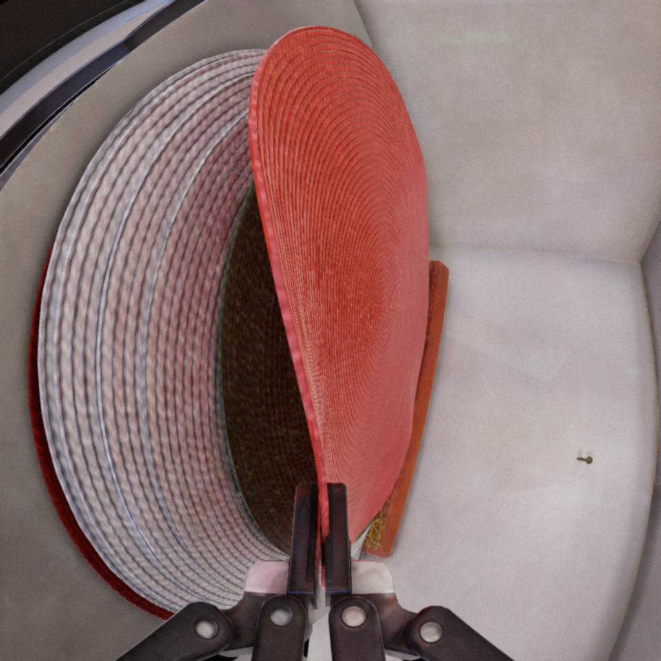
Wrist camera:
What distance separates the red placemat near (x=330, y=151) from the camera (centimetres)?
=> 14.0 cm
Determine whether the round place mat near (x=78, y=201) is positioned at a distance of less than 3 cm from the camera. Answer yes or no.
=> No
Check: point (x=446, y=343) nearer than 100 cm to camera? Answer yes or no.
=> Yes
For this image, determine the depth of point (x=463, y=358). (Unit: centimetres)
=> 47.9 cm
Measure the round place mat near (x=78, y=201) to the red placemat near (x=330, y=151), straight line. (Unit: centimetres)
=> 10.7 cm
What is the Euclidean distance between point (x=412, y=295) and point (x=4, y=306) (centimetres)?
=> 32.6 cm
Compute the depth of point (x=108, y=261) in camera coordinates. (Unit: centimetres)
=> 8.3 cm
